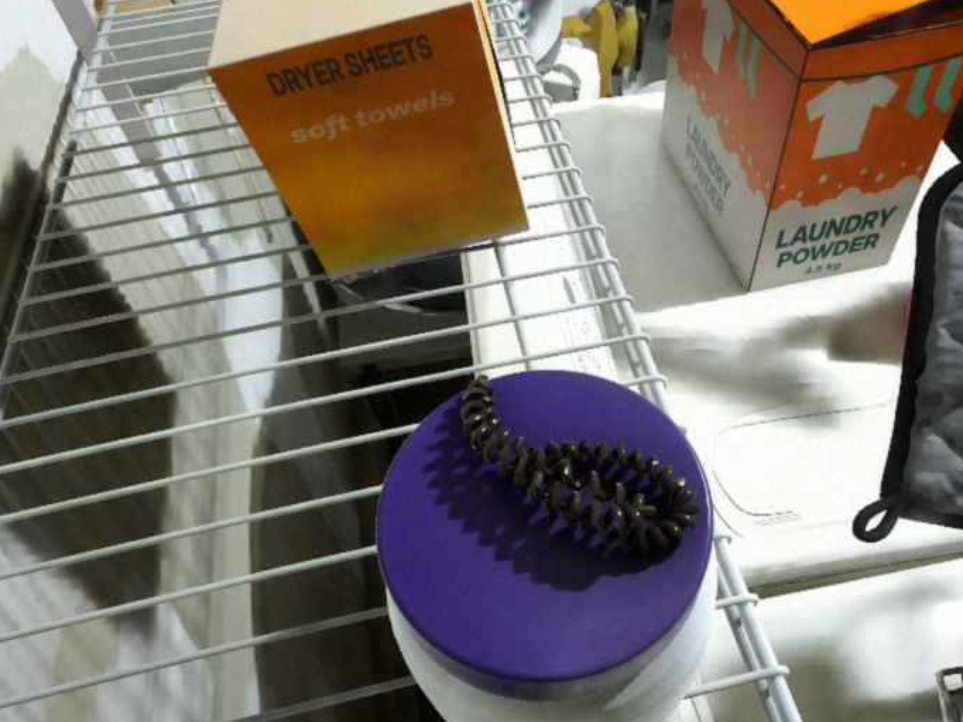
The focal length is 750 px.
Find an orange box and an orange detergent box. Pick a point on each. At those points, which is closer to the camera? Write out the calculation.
Orange box: at (362, 62), depth ≈ 28.9 cm
Orange detergent box: at (760, 78), depth ≈ 65.4 cm
Comparison: 28.9 < 65.4
Closer to the camera: orange box
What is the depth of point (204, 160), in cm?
88.2
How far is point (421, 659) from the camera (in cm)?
20.3
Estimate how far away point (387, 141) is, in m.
0.318
